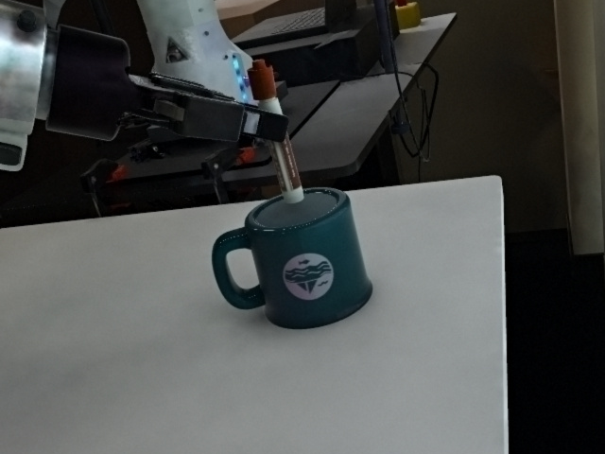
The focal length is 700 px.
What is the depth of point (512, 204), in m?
2.42
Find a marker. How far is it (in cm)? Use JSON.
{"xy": [284, 155], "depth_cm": 57.7}
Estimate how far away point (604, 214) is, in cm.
194.9
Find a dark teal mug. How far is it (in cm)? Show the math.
Position in the image: (336, 283)
Edges: (216, 282), (360, 245)
Apparent span = √((360 - 216)² + (282 - 245)²) = 149 px
Real span ≈ 13.0 cm
Depth = focal length · real span / apparent span = 700 · 13.0 / 149 = 61.1 cm
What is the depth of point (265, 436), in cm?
48.4
